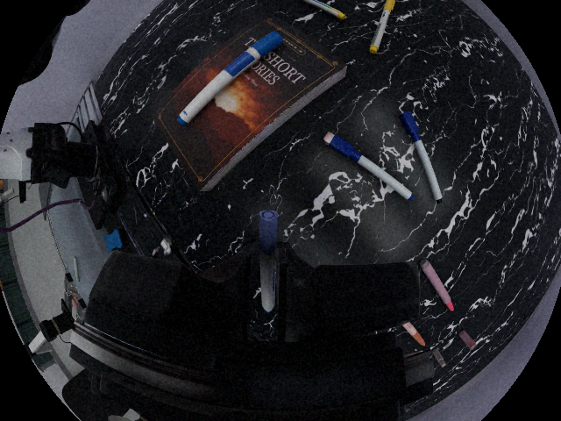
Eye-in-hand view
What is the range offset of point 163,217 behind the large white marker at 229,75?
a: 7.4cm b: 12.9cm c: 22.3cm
a

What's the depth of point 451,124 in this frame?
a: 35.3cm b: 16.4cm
b

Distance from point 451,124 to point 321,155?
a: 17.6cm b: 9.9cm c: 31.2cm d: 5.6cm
a

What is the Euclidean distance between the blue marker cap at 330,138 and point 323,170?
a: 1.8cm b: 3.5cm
b

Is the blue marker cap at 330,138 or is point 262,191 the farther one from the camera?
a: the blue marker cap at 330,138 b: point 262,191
b

